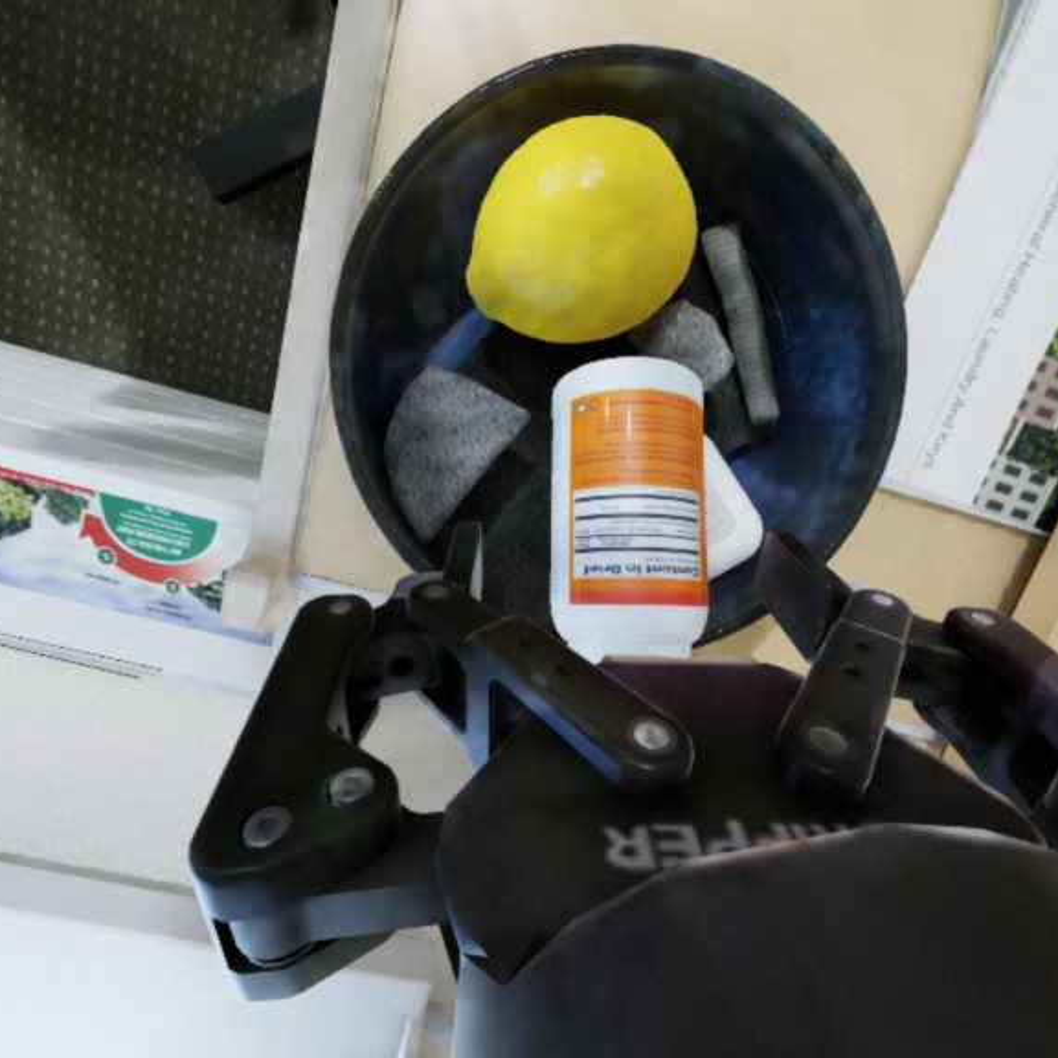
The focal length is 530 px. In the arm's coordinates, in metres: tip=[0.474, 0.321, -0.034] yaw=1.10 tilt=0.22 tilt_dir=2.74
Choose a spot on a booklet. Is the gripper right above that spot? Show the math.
Booklet: pixel (1005, 26)
Spot straight below the gripper: (604, 521)
Error right in the picture ≈ 0.148 m
Error up in the picture ≈ 0.192 m
Picture right, in the arm's axes = (cos(yaw), sin(yaw)) = (cos(1.10), sin(1.10)) = (0.454, 0.891)
Picture up, in the arm's axes = (-sin(yaw), cos(yaw)) = (-0.891, 0.454)
Move = error right * picture right + error up * picture up = 0.148 * (0.454, 0.891) + 0.192 * (-0.891, 0.454) = (-0.104, 0.219) m
New position = tip + move = (0.474, 0.321) + (-0.104, 0.219) = (0.370, 0.540) m
Distance to move = sqrt((-0.104)^2 + 0.219^2) = 0.242 m
Lined up (within 0.02 m)? 0.242 >= 0.02, so no
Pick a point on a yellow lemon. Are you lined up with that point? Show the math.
Yellow lemon: pixel (583, 259)
Spot straight below the gripper: (604, 521)
Error right in the picture ≈ -0.016 m
Error up in the picture ≈ 0.080 m
Picture right, in the arm's axes = (cos(yaw), sin(yaw)) = (cos(1.10), sin(1.10)) = (0.454, 0.891)
Picture up, in the arm's axes = (-sin(yaw), cos(yaw)) = (-0.891, 0.454)
Move = error right * picture right + error up * picture up = -0.016 * (0.454, 0.891) + 0.080 * (-0.891, 0.454) = (-0.079, 0.022) m
New position = tip + move = (0.474, 0.321) + (-0.079, 0.022) = (0.395, 0.343) m
Distance to move = sqrt((-0.079)^2 + 0.022^2) = 0.082 m
Lined up (within 0.02 m)? 0.082 >= 0.02, so no
